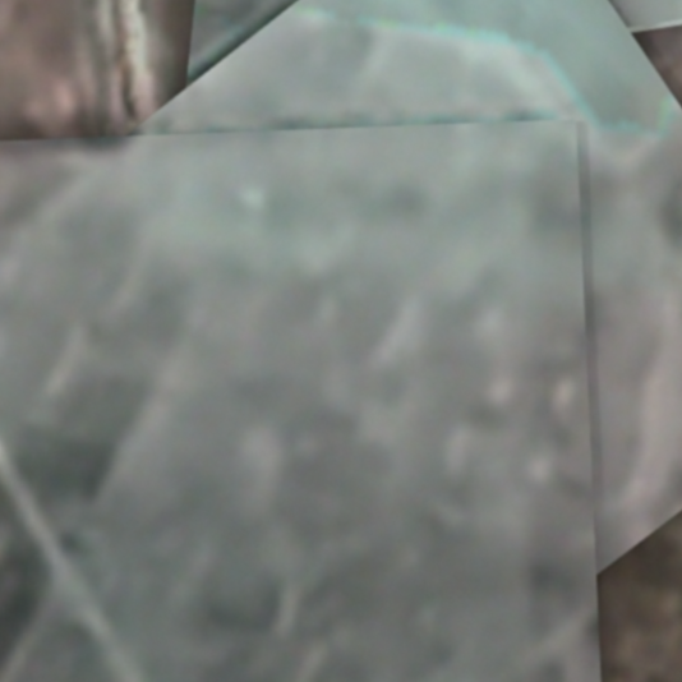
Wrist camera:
Need depth of the spot at 528,238 from the camera. 11.9 centimetres
Less than 8 centimetres between the lens and the spot at 673,197? Answer yes or no. no
distance from camera to the spot at 399,30? 11.9 centimetres
From the spot at 630,93, how far is the spot at 212,414? 5.7 centimetres
Based on this photo, what's the distance between the spot at 528,238 and the spot at 603,253? 1.0 centimetres
I want to know how far the spot at 304,312 is from the camera. 11.7 centimetres
how far is it the spot at 304,312 to the spot at 673,197 4.2 centimetres
distance camera the spot at 603,253 12.2 centimetres
